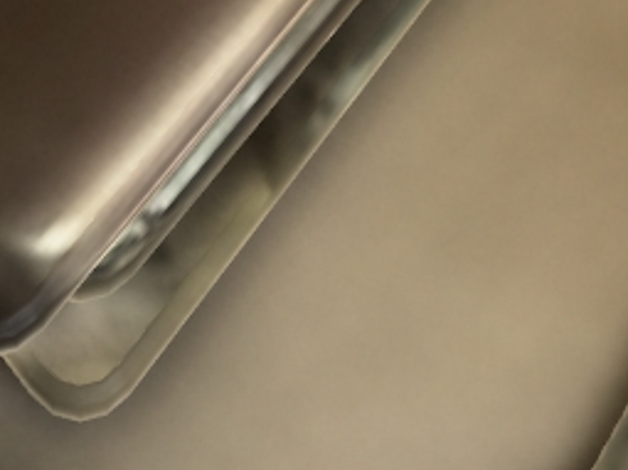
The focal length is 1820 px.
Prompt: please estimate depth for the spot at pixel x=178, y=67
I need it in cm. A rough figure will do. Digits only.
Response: 23

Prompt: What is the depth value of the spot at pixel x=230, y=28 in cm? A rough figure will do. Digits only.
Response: 23

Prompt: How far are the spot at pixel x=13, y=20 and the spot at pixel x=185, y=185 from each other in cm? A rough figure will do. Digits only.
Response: 3

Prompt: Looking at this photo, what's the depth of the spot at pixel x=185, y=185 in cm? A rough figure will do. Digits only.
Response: 23

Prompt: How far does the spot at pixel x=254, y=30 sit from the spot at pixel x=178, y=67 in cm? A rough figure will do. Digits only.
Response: 1

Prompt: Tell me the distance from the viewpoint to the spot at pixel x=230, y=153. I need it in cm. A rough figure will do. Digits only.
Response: 24

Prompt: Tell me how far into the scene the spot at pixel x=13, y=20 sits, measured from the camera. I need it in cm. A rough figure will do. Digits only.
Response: 23

